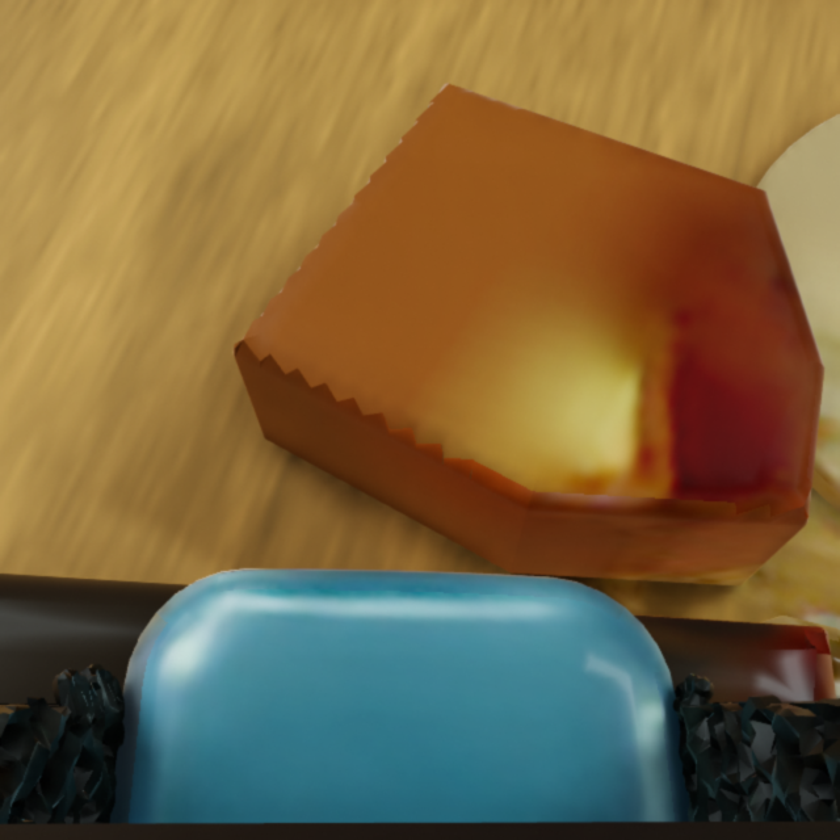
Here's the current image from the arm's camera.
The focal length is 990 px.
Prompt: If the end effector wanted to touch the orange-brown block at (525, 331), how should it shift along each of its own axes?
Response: 0.8 inches to the right, 1.7 inches up and 3.5 inches forward to get there.

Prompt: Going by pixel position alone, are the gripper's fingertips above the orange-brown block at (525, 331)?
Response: No.

